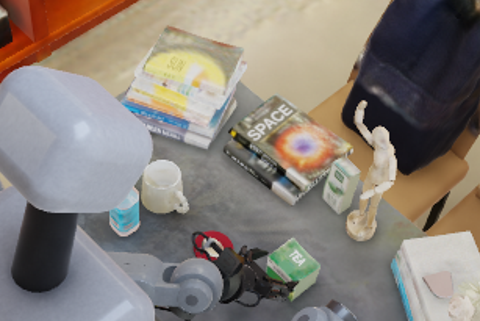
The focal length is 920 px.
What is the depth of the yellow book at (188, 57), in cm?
221.4
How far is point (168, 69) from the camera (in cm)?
214.0
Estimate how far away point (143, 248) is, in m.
1.964
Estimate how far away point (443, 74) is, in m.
2.314
